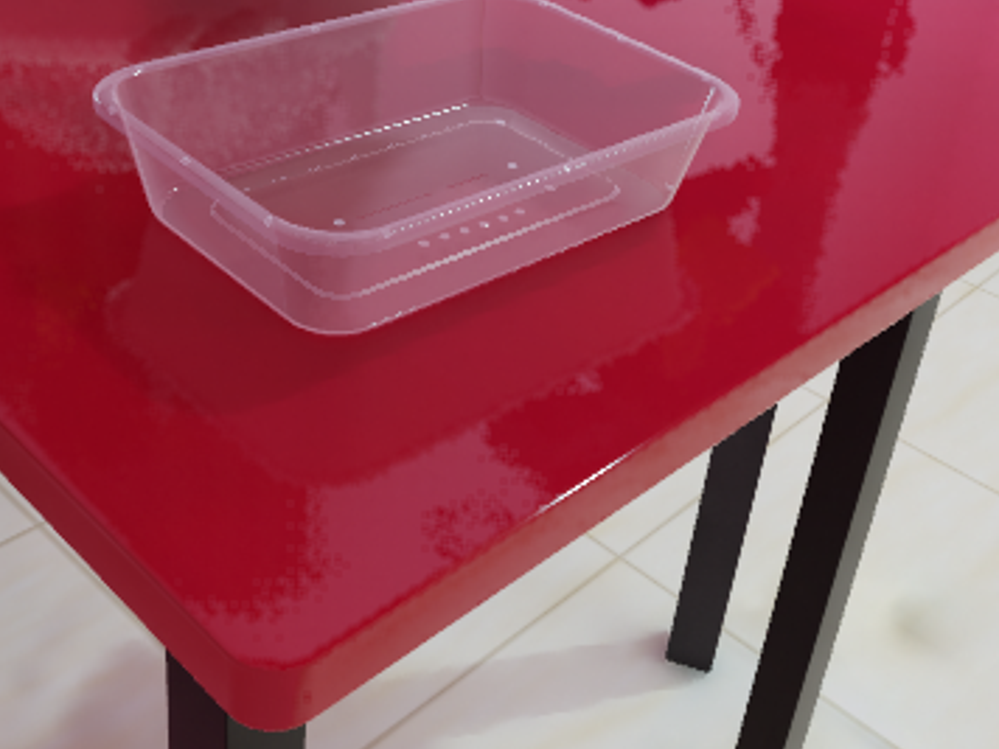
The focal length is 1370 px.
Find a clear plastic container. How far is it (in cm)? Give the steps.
Position in the image: (225, 164)
Edge pixels: (157, 218), (731, 88)
Span in the image = sqrt((731 - 157)^2 + (218 - 88)^2) = 589 px
Actual span ≈ 18.0 cm
Distance from the camera = focal length * actual span / span in the image = 1370 * 18.0 / 589 = 41.9 cm
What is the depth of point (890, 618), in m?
1.31
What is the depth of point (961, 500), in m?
1.47
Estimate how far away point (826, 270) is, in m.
0.41
